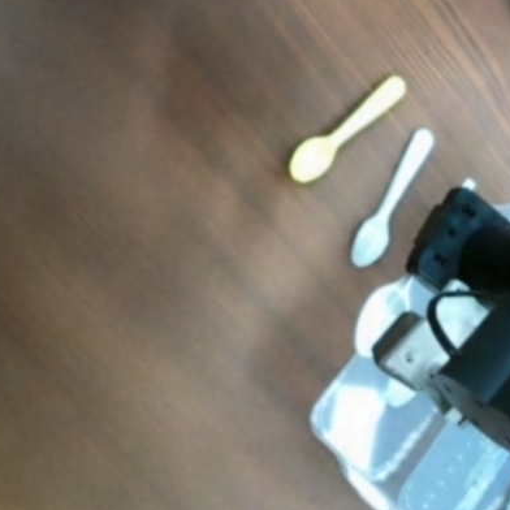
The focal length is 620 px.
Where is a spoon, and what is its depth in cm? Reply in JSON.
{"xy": [375, 245], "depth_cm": 61.5}
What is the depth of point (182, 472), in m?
0.547
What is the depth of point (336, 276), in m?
0.611
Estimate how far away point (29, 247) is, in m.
0.503
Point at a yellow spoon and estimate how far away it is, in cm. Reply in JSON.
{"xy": [305, 160], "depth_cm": 59.7}
